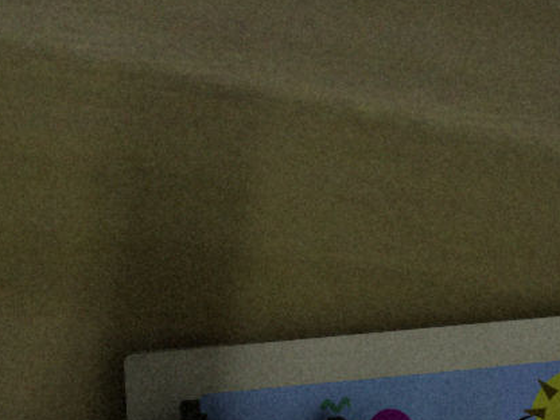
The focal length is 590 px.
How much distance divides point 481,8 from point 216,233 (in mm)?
76

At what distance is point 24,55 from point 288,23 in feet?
0.17

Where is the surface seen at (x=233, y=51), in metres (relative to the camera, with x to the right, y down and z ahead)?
(-0.010, -0.032, 0.123)

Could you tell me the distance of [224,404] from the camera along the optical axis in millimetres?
108

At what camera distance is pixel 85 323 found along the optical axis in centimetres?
11.2

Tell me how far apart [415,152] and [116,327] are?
0.232ft

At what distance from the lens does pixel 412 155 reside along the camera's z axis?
12.5 cm

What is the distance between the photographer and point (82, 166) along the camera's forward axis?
0.12 metres

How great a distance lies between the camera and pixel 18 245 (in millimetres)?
112

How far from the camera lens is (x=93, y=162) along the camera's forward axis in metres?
0.12

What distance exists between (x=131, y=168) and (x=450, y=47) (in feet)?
0.24

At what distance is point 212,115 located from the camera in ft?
0.40

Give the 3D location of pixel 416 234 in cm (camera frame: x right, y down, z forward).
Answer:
(2.8, 0.5, 12.3)

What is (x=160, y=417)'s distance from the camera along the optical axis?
0.11 metres

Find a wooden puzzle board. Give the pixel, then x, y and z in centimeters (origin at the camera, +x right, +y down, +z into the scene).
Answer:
[160,408], at (-2.2, 3.6, 10.6)
